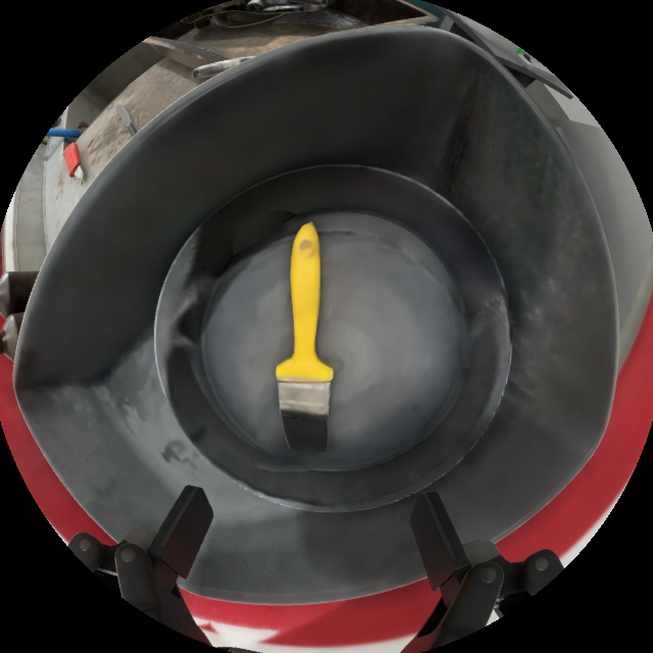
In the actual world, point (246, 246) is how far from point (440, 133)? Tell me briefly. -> Roughly 19.0 centimeters in a straight line.
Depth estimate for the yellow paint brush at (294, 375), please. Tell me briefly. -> 19.3 centimeters, roughly.
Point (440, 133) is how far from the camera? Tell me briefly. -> About 12.4 centimeters from the camera.
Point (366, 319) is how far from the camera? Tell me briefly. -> 20.0 centimeters or so.
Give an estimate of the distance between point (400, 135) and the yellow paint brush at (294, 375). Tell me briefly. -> About 22.0 centimeters apart.
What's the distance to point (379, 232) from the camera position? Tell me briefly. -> Roughly 18.8 centimeters from the viewpoint.
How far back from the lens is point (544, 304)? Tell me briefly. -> 13.0 centimeters or so.
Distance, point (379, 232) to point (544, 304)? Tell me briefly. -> About 15.6 centimeters, straight-line.
